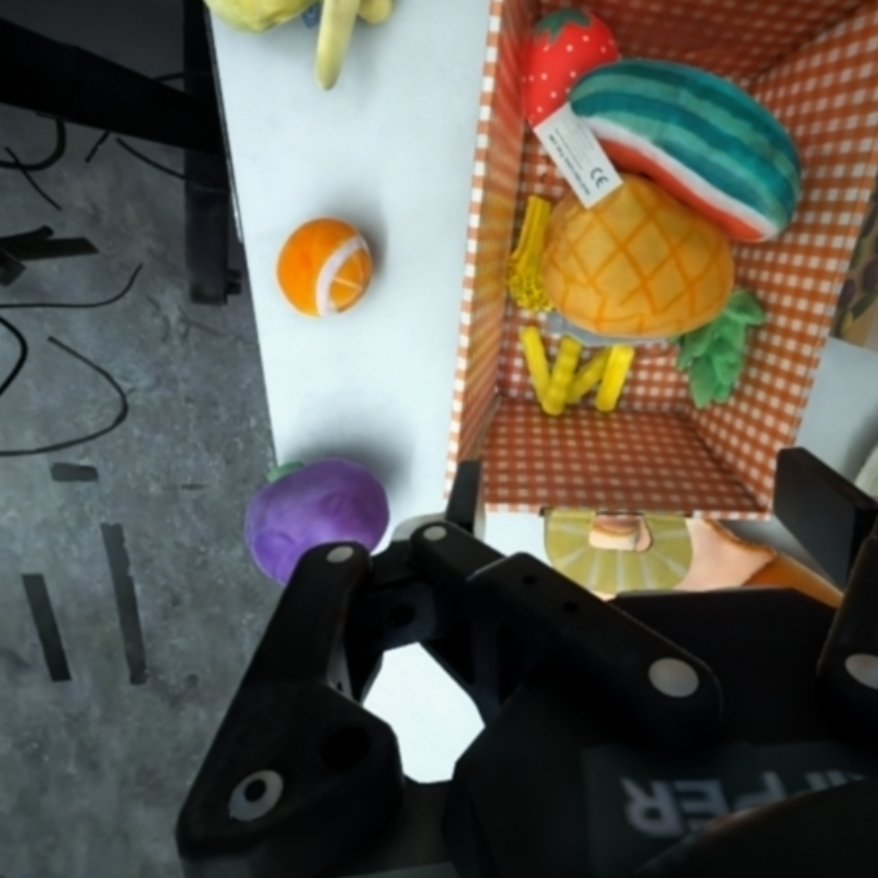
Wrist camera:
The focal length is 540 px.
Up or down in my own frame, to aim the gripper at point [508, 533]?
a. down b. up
a.
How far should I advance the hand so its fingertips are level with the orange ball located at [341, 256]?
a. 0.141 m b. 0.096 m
a.
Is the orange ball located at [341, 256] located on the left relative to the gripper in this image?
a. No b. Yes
b.
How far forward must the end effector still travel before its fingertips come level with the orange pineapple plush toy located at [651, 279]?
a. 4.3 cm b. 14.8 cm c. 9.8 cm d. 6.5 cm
c.
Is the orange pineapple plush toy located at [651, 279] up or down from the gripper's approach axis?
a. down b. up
b.
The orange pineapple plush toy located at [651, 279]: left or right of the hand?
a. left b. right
b.
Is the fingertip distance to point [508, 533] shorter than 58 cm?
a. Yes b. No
a.
